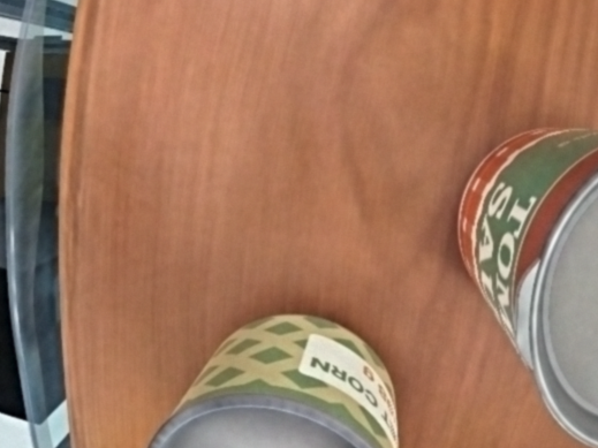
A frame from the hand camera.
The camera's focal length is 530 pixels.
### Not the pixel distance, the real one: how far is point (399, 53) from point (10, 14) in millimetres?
303 millimeters.

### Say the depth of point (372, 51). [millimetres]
157 millimeters.

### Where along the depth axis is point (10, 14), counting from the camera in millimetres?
321 millimeters.

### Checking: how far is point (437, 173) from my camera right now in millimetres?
161 millimeters.

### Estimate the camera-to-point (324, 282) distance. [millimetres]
172 millimeters.

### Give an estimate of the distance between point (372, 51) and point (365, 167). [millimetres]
36 millimeters.

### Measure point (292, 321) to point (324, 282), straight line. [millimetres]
23 millimeters.

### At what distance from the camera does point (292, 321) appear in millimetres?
154 millimeters.

